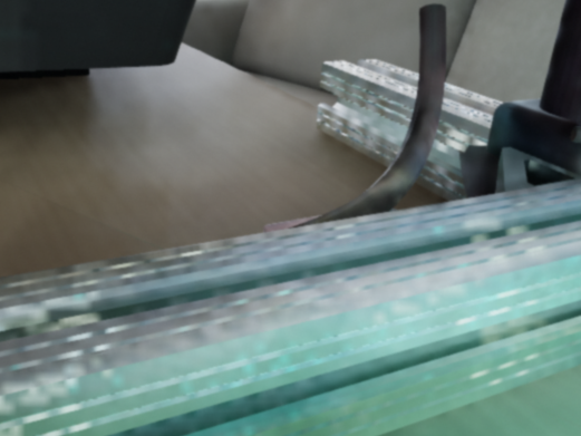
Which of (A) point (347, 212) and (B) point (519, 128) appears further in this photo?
(B) point (519, 128)

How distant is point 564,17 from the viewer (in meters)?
0.220

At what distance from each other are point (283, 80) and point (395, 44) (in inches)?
12.64

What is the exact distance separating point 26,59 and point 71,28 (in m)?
0.025

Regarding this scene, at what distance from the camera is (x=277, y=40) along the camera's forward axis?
5.089 feet

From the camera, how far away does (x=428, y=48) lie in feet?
0.778

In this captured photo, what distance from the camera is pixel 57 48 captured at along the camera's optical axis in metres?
0.279

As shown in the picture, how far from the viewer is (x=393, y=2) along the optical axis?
1356 mm

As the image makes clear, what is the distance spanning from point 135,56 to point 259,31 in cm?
135.6

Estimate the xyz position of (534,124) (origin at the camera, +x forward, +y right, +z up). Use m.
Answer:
(0.227, 0.086, 0.033)

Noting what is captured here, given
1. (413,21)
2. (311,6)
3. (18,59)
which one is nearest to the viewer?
(18,59)

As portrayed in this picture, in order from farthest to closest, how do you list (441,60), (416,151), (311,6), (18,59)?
(311,6), (18,59), (441,60), (416,151)

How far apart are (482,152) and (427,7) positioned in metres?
0.059

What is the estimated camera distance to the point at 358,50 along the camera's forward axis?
1.398 m

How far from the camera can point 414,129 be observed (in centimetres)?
22.3

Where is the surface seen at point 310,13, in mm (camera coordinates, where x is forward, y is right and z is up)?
(1484, 46, 475)

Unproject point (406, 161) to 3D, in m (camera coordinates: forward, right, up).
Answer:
(0.212, 0.038, 0.019)

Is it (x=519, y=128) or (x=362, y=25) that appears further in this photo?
(x=362, y=25)

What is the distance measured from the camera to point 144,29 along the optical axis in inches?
11.49

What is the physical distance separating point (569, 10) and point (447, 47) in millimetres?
1148

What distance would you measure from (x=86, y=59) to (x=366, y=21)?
1.184 meters

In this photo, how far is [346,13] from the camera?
1.421 metres
